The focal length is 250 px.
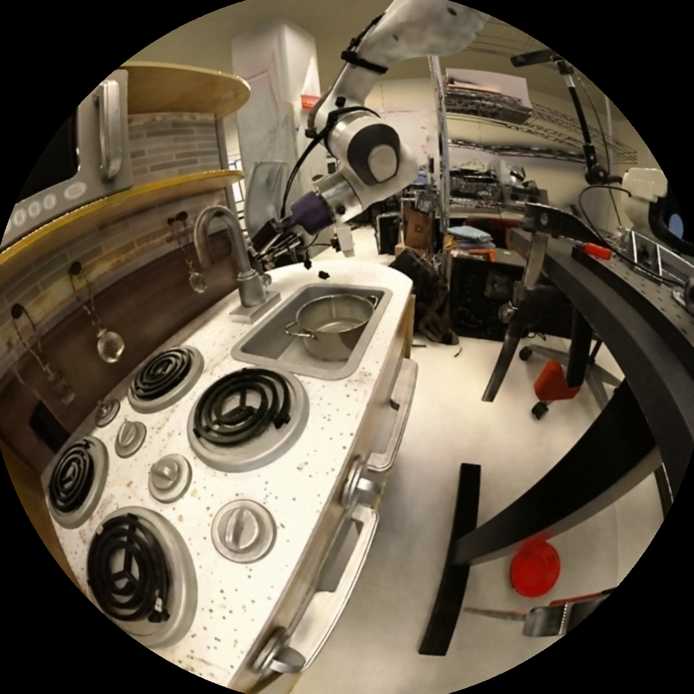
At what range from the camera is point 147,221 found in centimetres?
26.9

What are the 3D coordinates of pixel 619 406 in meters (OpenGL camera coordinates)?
(0.229, -0.050, -0.113)

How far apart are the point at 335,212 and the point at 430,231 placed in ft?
4.930

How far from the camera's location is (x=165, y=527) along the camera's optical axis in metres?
0.121

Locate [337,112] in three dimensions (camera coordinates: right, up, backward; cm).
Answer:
(-1.4, 32.3, -23.6)

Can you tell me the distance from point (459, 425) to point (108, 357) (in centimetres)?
98.5

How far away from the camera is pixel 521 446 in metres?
0.694

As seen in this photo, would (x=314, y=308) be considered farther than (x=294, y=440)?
Yes

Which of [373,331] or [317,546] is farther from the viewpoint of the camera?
[373,331]

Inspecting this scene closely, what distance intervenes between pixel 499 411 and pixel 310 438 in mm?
913

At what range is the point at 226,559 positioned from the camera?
118mm

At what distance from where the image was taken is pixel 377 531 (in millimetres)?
560

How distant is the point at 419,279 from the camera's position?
44.63 inches

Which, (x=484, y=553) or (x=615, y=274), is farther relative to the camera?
(x=484, y=553)

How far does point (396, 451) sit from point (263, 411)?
0.205 m

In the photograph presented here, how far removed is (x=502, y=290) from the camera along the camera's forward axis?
3.505 ft

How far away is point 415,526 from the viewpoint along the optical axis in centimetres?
55.8
